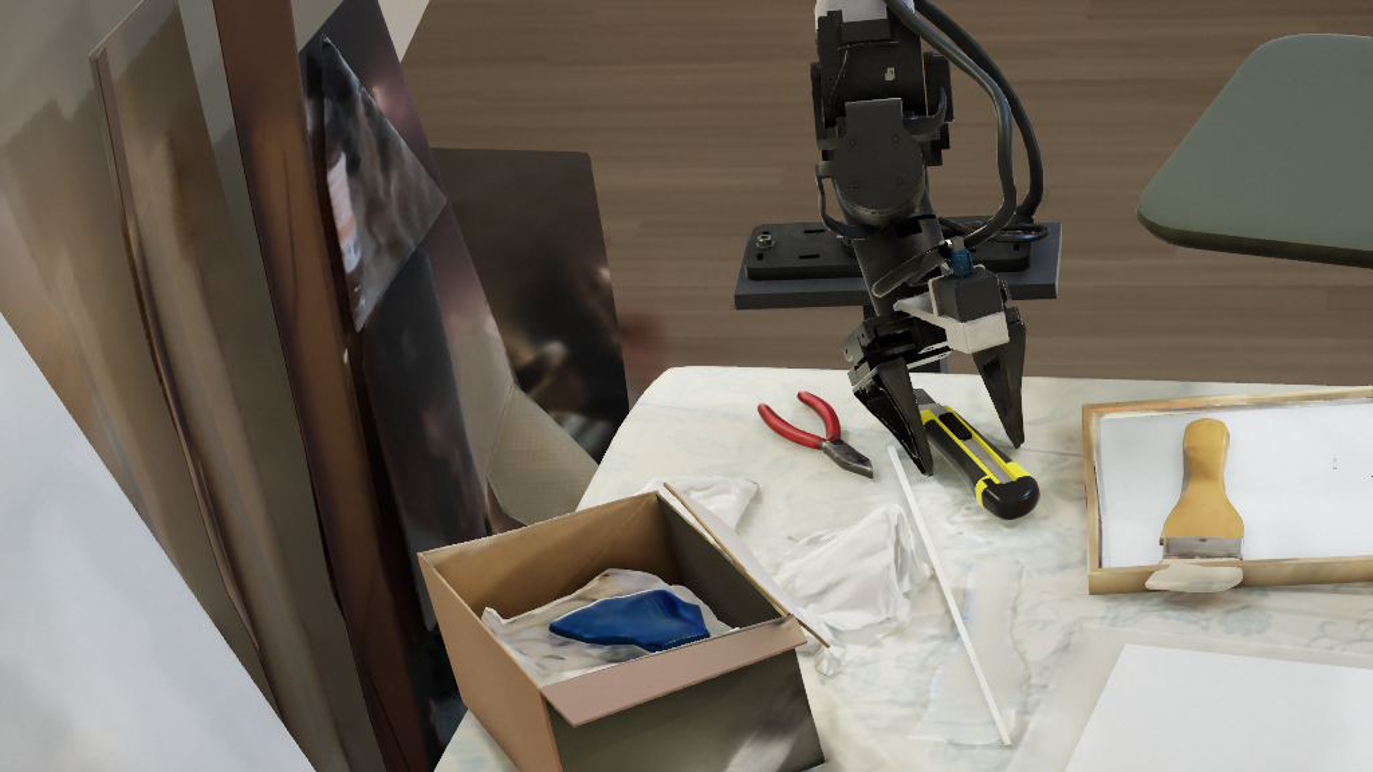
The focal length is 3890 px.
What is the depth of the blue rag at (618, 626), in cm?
225.5
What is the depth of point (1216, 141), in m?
3.176
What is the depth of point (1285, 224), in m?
3.034
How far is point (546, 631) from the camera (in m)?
2.248
